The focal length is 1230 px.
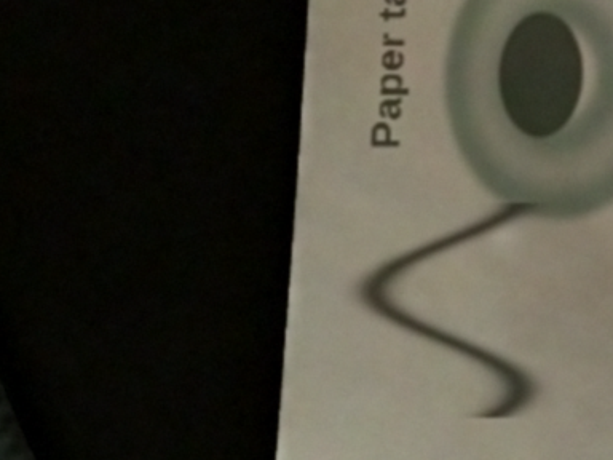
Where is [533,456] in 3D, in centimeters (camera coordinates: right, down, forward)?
(2.2, 2.2, 11.9)

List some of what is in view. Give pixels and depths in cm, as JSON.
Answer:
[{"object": "paper tape box", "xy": [508, 331], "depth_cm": 12.2}]

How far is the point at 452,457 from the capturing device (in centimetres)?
12.0

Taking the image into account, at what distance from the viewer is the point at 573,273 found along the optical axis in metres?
0.123

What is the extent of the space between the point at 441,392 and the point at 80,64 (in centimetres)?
6.1

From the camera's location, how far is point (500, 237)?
4.90 inches

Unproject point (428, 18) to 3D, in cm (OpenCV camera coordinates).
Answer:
(1.3, -2.3, 13.0)

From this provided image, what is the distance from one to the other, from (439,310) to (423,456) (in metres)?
0.015

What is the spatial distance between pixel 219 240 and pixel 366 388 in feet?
0.100

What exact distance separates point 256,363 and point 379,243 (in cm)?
2.4

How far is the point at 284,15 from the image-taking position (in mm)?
149

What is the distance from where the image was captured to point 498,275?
0.406ft

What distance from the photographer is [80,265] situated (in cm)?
14.6

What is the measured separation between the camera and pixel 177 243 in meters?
0.145

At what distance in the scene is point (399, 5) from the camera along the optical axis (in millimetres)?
131
